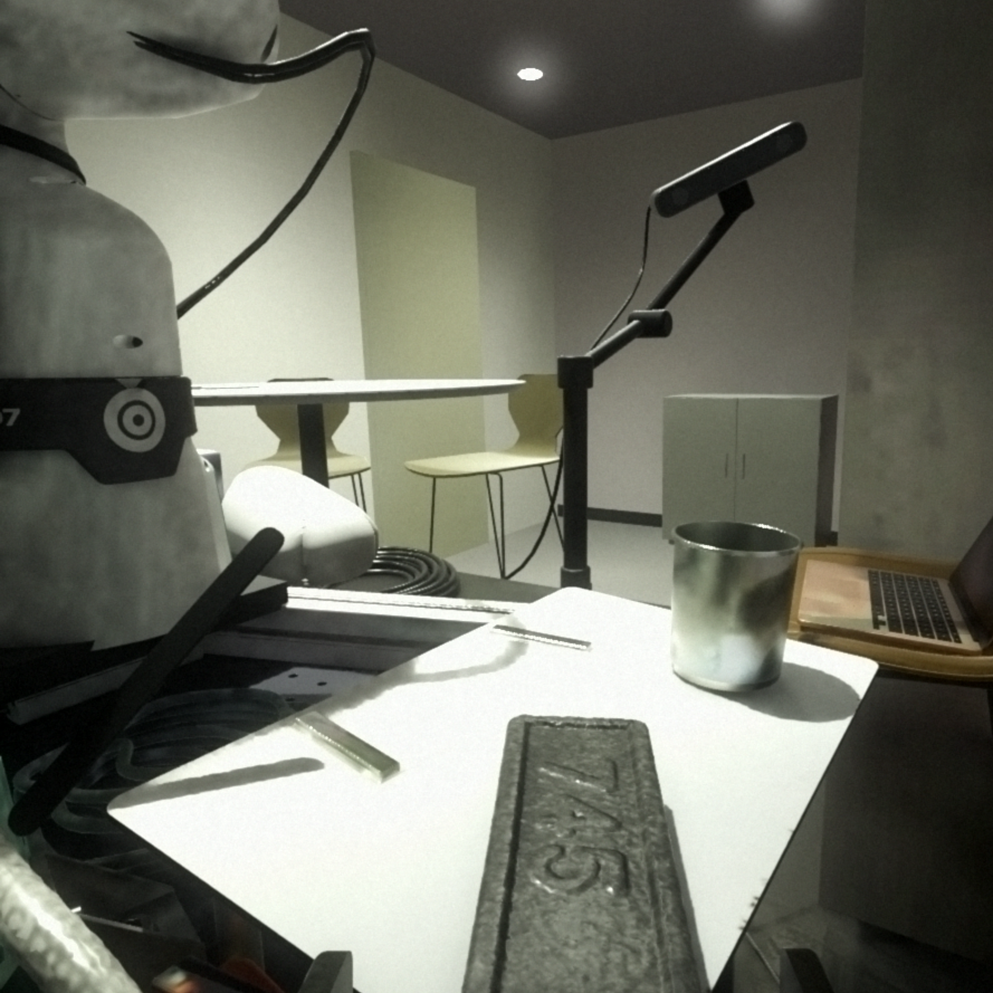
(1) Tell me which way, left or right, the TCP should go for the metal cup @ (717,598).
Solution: Right.
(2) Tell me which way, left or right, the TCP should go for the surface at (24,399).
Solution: Left.
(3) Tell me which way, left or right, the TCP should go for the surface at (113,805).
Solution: Left.
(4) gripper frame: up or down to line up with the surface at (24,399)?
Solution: Up.
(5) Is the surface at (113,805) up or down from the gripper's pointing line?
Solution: Down.
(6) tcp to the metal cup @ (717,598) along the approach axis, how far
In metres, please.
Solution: 0.184 m.
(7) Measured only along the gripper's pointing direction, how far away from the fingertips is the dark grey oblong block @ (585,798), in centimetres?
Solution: 6.1 cm.
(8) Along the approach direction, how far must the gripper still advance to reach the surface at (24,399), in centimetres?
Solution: 21.4 cm.
